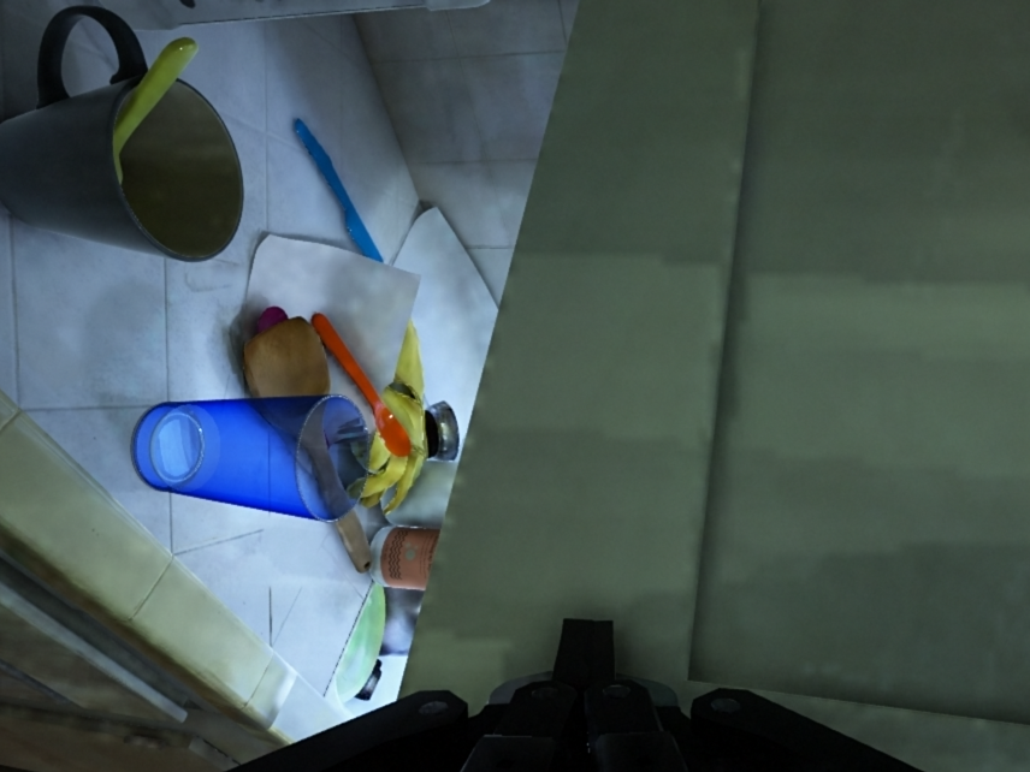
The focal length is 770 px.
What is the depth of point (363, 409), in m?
0.734
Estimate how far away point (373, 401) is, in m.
0.738
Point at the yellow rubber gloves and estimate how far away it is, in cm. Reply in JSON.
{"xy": [386, 470], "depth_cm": 75.4}
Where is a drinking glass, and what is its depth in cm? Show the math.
Location: (318, 476)
Edge pixels: (250, 398), (250, 507)
Size in the image = 507 − 398 = 109 px
Actual size ≈ 7.3 cm
Distance = focal length × actual size / size in the image = 770 × 7.3 / 109 = 51.6 cm
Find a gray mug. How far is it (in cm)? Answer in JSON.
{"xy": [75, 178], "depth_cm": 38.9}
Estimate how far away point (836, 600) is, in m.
0.189
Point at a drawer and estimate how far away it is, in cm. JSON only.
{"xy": [92, 657], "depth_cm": 62.2}
